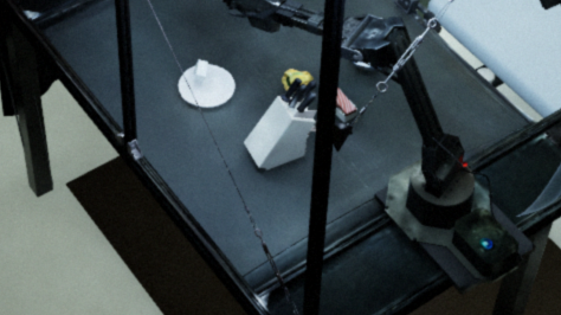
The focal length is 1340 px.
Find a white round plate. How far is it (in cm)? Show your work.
Position in the image: (220, 83)
Endpoints: (179, 85), (235, 85)
Span in pixels = 235 - 179 = 56 px
Actual span ≈ 12.2 cm
Distance from the camera = focal length · actual span / span in pixels = 1340 · 12.2 / 56 = 291.9 cm
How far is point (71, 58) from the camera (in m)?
2.952
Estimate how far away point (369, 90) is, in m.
2.891
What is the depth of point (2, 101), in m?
3.436
